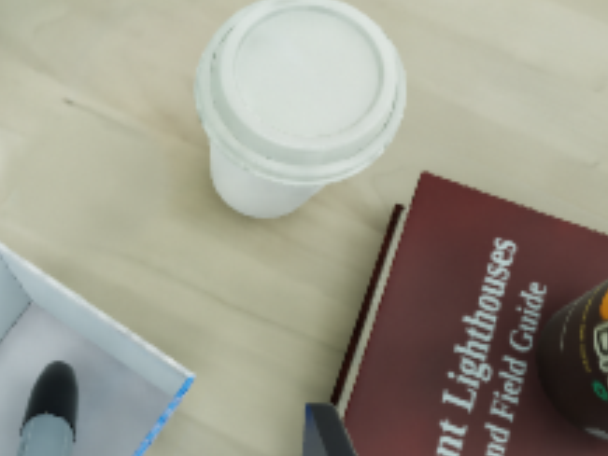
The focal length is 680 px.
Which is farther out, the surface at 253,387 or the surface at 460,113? surface at 460,113
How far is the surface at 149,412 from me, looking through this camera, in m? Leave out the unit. 0.306
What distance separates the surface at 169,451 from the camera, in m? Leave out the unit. 0.304
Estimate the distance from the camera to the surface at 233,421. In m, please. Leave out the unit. 0.316
